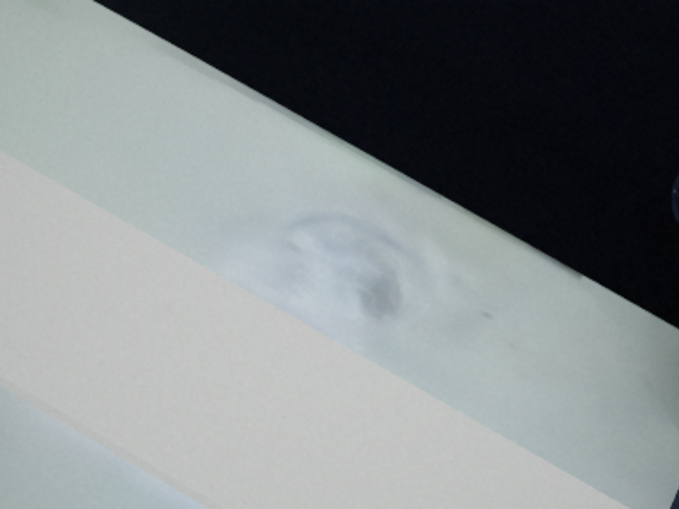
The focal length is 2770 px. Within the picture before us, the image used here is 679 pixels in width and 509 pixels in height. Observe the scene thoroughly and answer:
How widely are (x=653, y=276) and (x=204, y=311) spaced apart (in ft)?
6.585

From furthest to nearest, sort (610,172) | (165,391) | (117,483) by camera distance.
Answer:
(610,172) → (117,483) → (165,391)

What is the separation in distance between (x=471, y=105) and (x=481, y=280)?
3.184 feet

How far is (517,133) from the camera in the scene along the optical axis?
154.20 inches

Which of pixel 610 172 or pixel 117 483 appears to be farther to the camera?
pixel 610 172

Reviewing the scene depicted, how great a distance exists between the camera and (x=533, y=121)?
12.875 feet

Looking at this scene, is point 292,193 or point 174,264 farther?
point 292,193

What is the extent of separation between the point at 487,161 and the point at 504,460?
205.7 cm

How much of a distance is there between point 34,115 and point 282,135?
0.275 m

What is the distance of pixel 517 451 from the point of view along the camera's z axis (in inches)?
73.43

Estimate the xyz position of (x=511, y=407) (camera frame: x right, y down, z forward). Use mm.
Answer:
(183, 162, 2939)

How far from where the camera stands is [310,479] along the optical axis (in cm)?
185.6

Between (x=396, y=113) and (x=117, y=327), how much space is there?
2.059m

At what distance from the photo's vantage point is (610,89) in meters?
3.944

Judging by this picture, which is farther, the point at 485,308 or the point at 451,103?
the point at 451,103

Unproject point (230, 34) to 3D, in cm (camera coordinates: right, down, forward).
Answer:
(-15.6, -31.6, 397.0)

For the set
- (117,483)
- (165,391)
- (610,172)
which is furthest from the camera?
(610,172)

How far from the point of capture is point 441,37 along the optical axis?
13.032 ft

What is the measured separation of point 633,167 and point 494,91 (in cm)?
22.7

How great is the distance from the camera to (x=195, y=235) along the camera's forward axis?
3.009m

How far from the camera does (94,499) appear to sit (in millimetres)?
2895

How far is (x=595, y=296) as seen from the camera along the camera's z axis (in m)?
2.987

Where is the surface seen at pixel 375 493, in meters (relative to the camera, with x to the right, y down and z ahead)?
(0.024, 0.160, 1.853)
